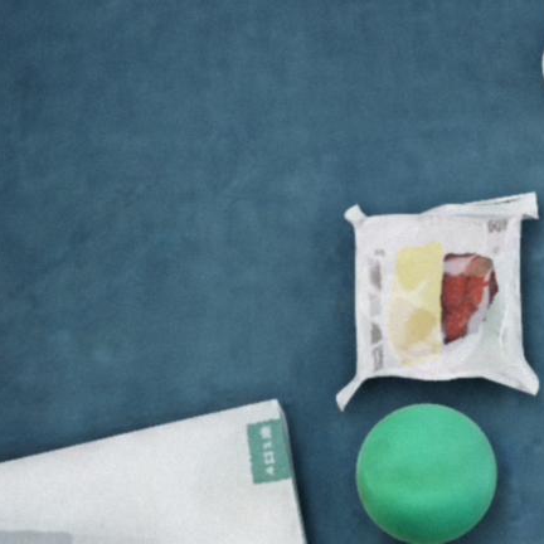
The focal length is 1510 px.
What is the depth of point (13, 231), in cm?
77.3
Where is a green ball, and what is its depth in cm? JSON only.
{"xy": [419, 485], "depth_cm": 64.5}
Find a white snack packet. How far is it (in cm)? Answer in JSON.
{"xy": [406, 286], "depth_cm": 71.8}
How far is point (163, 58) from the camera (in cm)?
81.1
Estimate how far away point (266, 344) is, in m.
0.74
